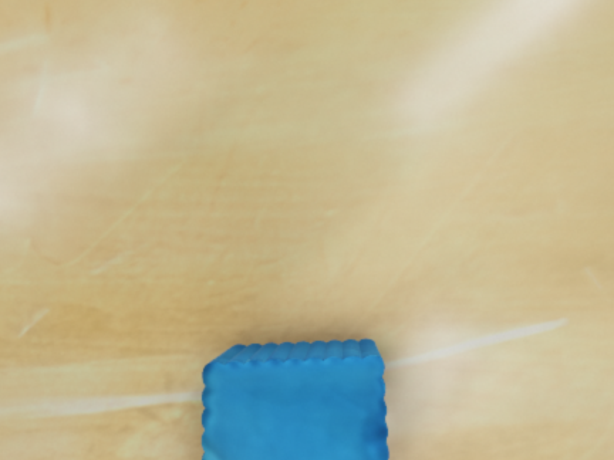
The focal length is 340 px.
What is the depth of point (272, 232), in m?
0.146
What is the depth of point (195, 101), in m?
0.148
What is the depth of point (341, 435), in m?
0.115
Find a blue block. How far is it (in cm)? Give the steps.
Pixel: (273, 429)
Opposite edges: (201, 421), (386, 412)
Size in the image = √((386 − 201)² + (421 − 412)²) = 185 px
True size ≈ 6.3 cm
Distance = focal length × true size / size in the image = 340 × 6.3 / 185 = 11.6 cm
